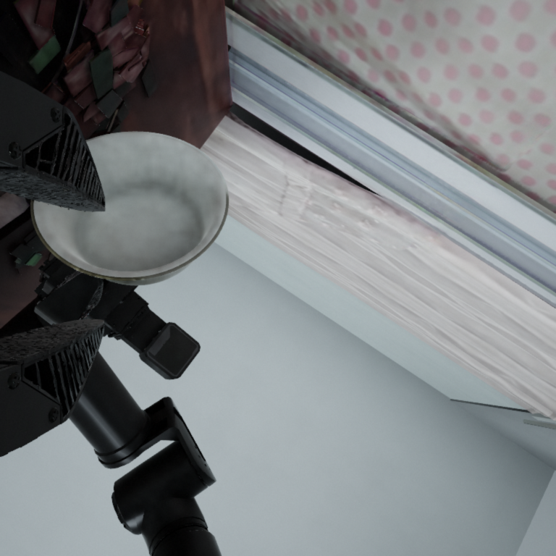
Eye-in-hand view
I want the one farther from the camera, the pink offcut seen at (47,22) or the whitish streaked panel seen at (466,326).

the whitish streaked panel

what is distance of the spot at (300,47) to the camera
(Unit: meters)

approx. 0.841 meters

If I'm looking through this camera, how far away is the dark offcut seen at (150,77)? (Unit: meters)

approx. 0.617 meters

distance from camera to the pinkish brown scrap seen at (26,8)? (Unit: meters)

approx. 0.389 meters

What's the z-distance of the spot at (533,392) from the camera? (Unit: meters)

approx. 1.411 meters

